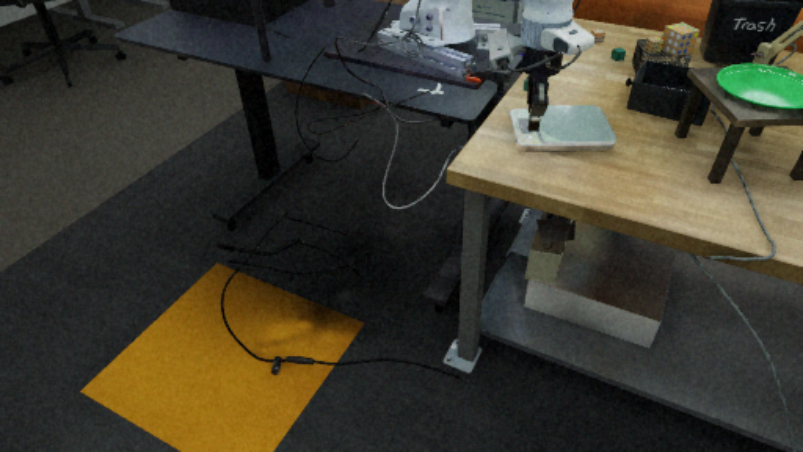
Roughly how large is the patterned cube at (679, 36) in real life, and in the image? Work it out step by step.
Physical size ≈ 8.0 cm
Edge pixels: (673, 56), (684, 23)
Size in the image = √((684 − 673)² + (56 − 23)²) = 35 px
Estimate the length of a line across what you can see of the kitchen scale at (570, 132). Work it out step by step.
Physical size ≈ 20.5 cm
Edge pixels: (511, 129), (610, 127)
Size in the image = √((610 − 511)² + (129 − 127)²) = 99 px
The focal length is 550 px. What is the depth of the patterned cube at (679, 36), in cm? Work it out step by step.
Depth = focal length × physical size / size in the image = 550 × 8.0 / 35 = 125.7 cm
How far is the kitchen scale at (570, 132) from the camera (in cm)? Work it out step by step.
Depth = focal length × physical size / size in the image = 550 × 20.5 / 99 = 113.9 cm
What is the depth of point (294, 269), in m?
1.917
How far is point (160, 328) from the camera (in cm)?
172.8
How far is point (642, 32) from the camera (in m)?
1.610
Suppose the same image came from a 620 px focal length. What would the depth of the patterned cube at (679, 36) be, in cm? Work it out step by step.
Depth = focal length × physical size / size in the image = 620 × 8.0 / 35 = 141.7 cm
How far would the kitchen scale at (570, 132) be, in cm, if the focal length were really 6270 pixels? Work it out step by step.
Depth = focal length × physical size / size in the image = 6270 × 20.5 / 99 = 1298.3 cm
